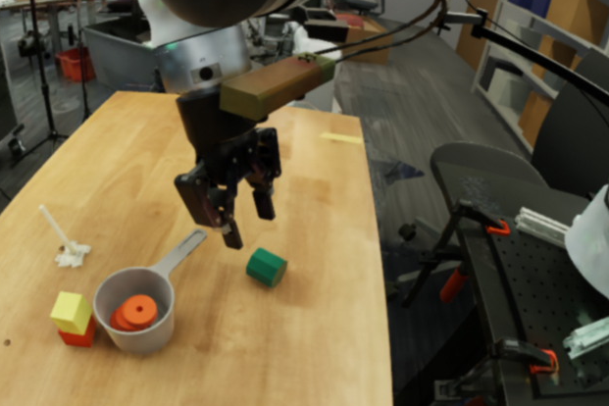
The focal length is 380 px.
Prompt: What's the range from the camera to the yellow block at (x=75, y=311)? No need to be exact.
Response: 36 cm.

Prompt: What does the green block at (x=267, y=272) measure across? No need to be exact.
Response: 5 cm.

